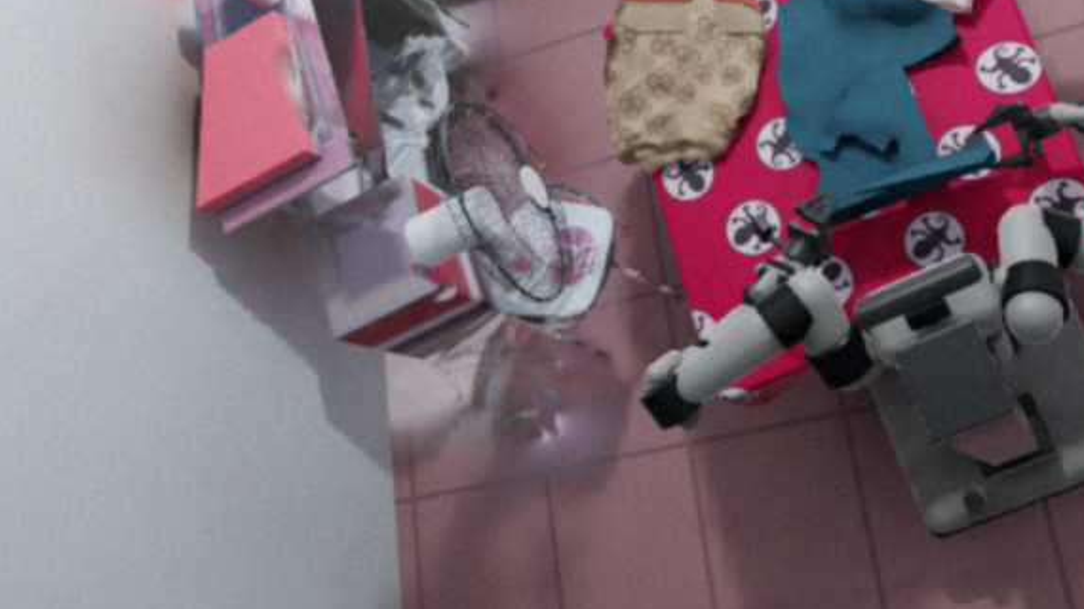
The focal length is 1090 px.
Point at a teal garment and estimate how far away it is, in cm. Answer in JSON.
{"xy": [841, 92], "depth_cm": 222.3}
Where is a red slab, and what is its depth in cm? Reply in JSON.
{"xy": [269, 94], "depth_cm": 240.4}
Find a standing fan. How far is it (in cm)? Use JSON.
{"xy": [575, 244], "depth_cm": 240.9}
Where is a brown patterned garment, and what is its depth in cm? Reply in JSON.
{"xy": [691, 107], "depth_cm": 231.5}
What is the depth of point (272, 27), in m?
2.452
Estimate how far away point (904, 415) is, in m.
2.379
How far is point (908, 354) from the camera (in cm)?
139.4
